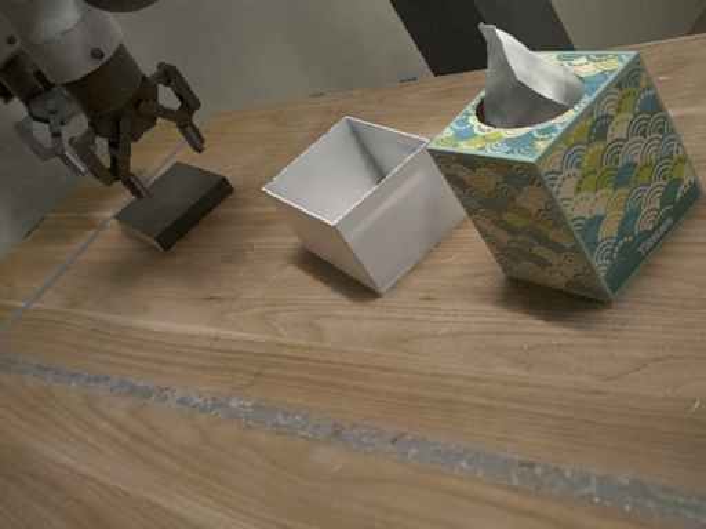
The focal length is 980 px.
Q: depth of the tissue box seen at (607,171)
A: 63.6 centimetres.
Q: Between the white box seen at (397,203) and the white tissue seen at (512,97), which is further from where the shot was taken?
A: The white box.
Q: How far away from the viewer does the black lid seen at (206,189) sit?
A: 116.7 centimetres.
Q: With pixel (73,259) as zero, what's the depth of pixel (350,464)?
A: -61.5 centimetres.
